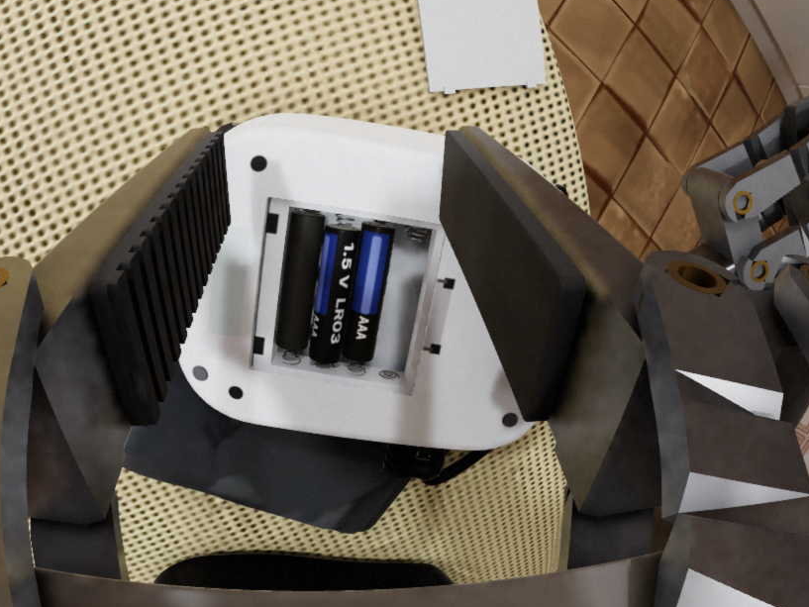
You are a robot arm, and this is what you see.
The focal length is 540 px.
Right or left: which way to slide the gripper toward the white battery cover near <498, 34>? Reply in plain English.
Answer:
Confirmed: right.
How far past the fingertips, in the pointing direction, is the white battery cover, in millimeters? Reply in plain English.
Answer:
106mm.
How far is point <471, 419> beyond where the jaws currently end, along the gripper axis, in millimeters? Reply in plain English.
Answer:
Point <471, 419>: 13mm.
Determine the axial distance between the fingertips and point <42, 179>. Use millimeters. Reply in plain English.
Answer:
Close to 57mm.
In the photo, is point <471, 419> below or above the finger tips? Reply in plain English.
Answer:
In the photo, point <471, 419> is below the finger tips.
